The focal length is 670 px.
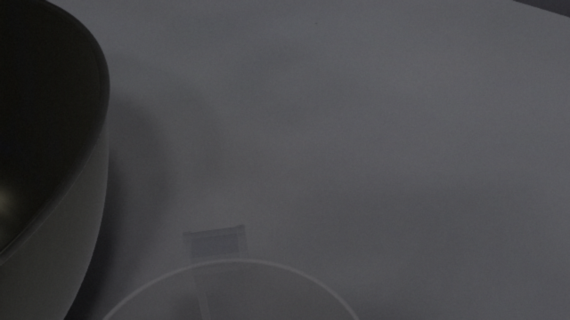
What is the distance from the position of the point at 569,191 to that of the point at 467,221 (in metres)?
0.051

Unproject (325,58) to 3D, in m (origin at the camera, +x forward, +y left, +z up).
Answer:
(0.391, -0.024, 0.060)

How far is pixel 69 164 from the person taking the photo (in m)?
0.275

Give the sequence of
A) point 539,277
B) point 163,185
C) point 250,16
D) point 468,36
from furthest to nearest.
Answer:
point 250,16 → point 468,36 → point 163,185 → point 539,277

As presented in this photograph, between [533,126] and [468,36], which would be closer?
[533,126]

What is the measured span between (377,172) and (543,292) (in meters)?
0.092

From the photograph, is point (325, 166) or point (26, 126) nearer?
point (26, 126)

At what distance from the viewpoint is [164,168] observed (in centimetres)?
32.2

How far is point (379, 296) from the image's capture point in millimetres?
257

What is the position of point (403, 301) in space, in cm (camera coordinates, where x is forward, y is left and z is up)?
(25.4, -4.5, -5.4)

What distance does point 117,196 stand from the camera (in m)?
0.309

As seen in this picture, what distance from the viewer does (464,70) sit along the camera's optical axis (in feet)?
1.223

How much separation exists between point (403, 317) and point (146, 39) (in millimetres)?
254

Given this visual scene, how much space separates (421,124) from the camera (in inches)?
13.28

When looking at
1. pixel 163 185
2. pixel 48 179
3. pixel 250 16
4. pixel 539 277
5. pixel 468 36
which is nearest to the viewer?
pixel 539 277

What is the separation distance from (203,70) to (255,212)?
12.3 cm

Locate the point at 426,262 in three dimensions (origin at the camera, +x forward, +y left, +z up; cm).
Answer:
(26.8, -5.7, -4.1)

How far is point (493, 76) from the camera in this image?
367 millimetres

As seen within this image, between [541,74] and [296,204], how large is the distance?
0.166 metres

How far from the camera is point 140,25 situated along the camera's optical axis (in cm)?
43.4

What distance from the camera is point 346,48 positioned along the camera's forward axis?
0.398m

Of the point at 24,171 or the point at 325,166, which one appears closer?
the point at 24,171
